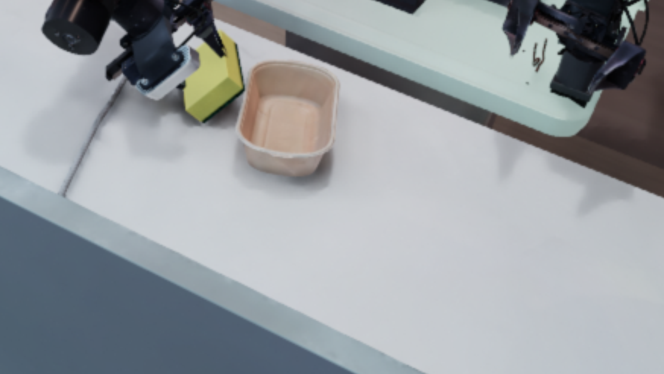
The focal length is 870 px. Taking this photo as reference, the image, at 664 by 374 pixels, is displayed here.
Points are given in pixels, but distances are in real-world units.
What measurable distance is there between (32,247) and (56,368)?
94mm

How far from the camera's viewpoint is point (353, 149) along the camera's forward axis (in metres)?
1.064

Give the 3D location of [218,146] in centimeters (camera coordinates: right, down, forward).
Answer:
(-13.5, -4.9, 103.3)

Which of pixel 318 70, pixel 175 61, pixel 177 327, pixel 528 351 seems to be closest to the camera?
pixel 177 327

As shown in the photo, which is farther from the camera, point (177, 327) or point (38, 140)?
point (38, 140)

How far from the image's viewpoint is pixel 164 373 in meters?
0.462

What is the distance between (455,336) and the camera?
86.6 centimetres

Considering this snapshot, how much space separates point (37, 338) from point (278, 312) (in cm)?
17.3

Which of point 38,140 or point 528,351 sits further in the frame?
point 38,140

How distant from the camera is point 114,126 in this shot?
1.034m

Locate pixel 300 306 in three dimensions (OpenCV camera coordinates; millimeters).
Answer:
(-31, 117, 868)

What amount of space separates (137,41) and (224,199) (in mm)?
209

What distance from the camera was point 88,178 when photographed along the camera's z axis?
3.157 ft

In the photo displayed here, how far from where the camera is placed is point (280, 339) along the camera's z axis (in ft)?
1.318

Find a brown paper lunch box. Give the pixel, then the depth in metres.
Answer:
(290, 111), 1.100 metres

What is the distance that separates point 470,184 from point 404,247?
14.5 cm

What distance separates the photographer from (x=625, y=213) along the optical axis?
1.045 meters

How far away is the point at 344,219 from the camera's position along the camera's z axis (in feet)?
3.180
